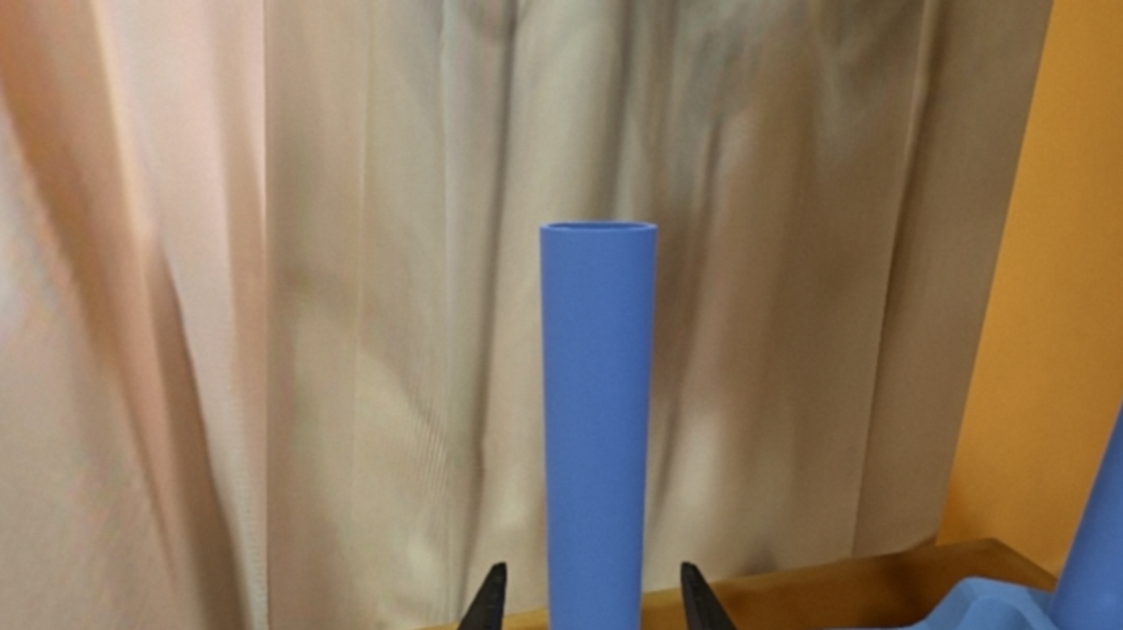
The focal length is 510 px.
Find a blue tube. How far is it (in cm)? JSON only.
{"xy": [592, 587], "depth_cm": 10.2}
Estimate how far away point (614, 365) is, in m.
0.09
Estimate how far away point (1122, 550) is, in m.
0.18
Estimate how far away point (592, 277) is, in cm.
8.3
